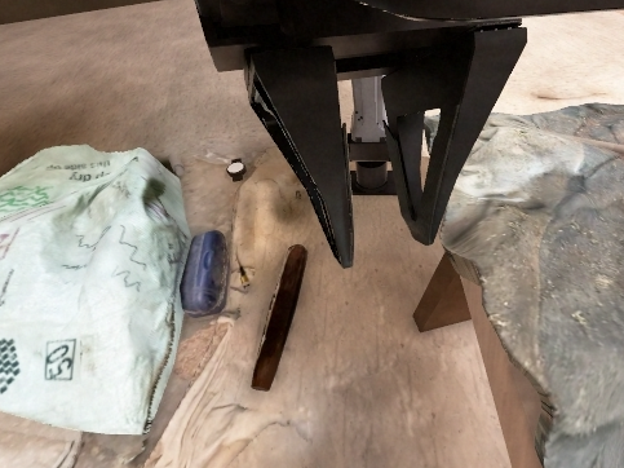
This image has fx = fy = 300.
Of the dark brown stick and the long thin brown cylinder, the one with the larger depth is the dark brown stick.
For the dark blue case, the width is 7.1 centimetres.
